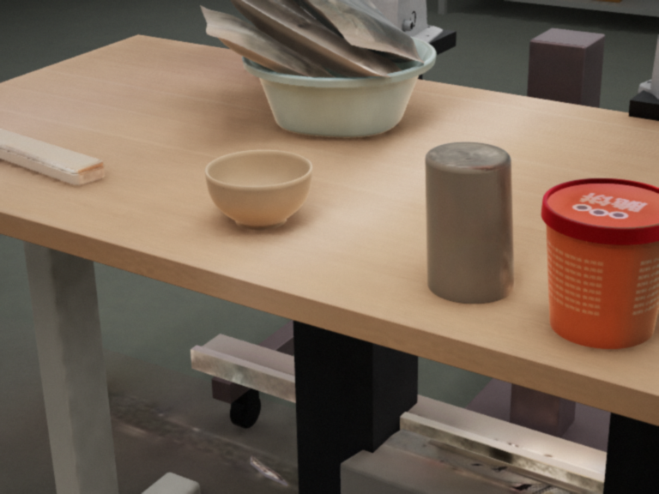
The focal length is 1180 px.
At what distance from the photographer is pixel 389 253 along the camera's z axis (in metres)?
1.041

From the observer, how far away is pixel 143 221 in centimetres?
111.7

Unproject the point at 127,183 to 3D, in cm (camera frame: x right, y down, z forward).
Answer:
(-20.8, -6.6, 121.2)

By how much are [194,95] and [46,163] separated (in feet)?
1.030

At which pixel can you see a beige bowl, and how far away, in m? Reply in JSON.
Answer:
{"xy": [246, 189], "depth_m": 1.049}

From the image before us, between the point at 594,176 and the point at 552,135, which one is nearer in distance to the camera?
the point at 594,176

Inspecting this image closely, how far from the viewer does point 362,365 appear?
1737 millimetres

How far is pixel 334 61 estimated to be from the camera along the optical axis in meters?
1.266

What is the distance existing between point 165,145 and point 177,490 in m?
0.784

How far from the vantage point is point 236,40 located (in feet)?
4.094

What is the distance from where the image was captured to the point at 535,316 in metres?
0.926

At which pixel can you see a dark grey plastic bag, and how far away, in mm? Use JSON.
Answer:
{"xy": [376, 34], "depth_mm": 1275}

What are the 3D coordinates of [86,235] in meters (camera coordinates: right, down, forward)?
(-0.225, -0.011, 1.089)

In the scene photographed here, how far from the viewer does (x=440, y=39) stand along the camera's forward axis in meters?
1.661

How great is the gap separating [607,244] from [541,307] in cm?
12.1

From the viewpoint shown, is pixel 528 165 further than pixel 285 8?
No

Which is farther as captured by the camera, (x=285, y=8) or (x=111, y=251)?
(x=285, y=8)

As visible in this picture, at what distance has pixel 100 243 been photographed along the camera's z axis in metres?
1.081

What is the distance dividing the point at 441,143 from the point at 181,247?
0.375 metres
